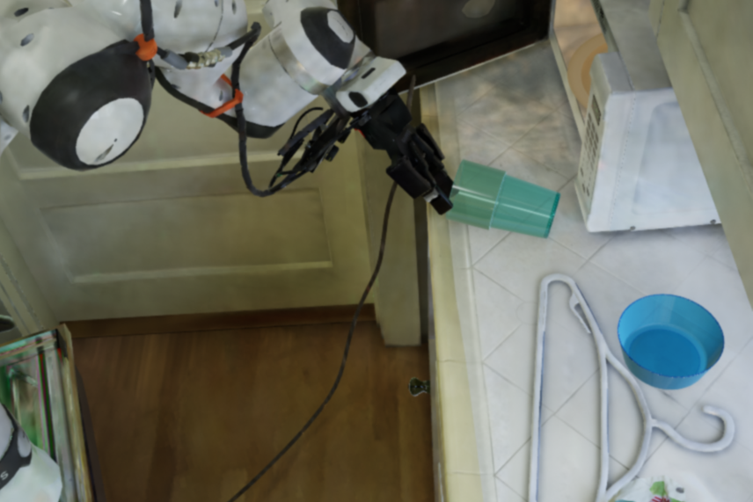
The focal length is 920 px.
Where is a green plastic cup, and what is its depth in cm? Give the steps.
Position in the image: (485, 197)
Edges: (452, 188), (554, 217)
Apparent size = √((554 − 452)² + (217 − 188)²) = 106 px
Real size ≈ 13.9 cm
Distance from the camera = focal length × real size ÷ apparent size = 920 × 13.9 ÷ 106 = 120.6 cm
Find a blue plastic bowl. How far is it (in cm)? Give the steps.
Position in the image: (656, 349)
Edges: (631, 303), (703, 375)
Apparent size = √((703 − 631)² + (375 − 303)²) = 102 px
Real size ≈ 12.1 cm
Distance from the camera = focal length × real size ÷ apparent size = 920 × 12.1 ÷ 102 = 109.1 cm
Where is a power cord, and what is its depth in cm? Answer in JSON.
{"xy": [325, 400], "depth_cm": 183.0}
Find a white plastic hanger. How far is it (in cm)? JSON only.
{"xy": [543, 299], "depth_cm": 118.8}
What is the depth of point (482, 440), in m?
1.07
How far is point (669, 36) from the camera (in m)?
0.94
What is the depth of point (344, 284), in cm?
228.1
